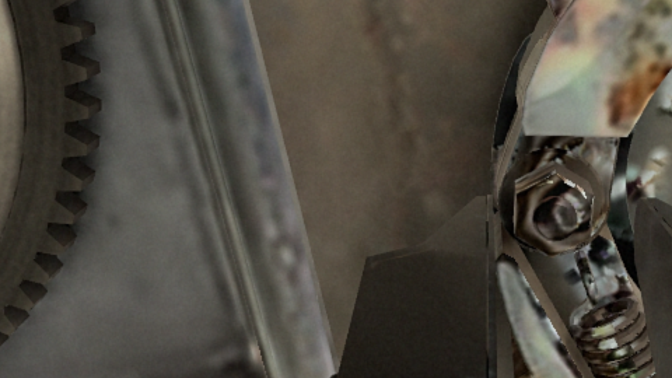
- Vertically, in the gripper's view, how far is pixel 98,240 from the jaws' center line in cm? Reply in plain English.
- For the arm to point straight at pixel 98,240, its up/down shift in the gripper's own frame is 1.7 cm down.
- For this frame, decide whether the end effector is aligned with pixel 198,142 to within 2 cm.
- No
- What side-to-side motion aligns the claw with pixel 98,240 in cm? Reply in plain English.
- Measured sideways from the fingers, the position of pixel 98,240 is 7.1 cm to the left.
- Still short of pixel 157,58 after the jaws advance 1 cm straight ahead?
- Yes
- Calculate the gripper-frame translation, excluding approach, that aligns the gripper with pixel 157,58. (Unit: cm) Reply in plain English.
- The sideways and vertical offset from the gripper's axis to pixel 157,58 is 5.8 cm to the left and 1.2 cm up.
